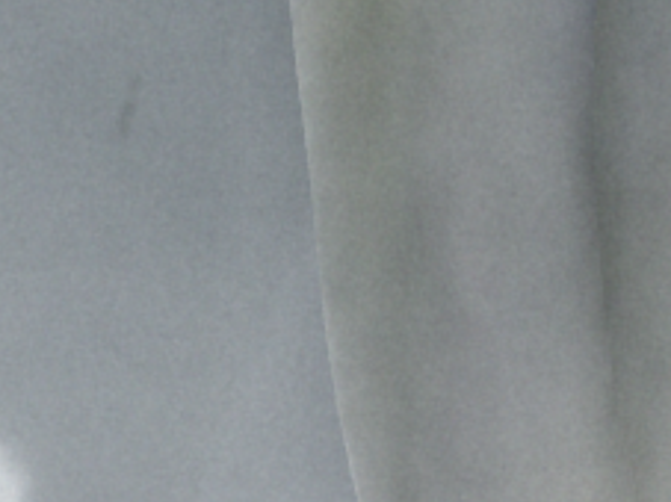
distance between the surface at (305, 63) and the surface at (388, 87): 9 mm.
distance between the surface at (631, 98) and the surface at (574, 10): 6 mm.
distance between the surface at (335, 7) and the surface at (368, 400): 23 mm.
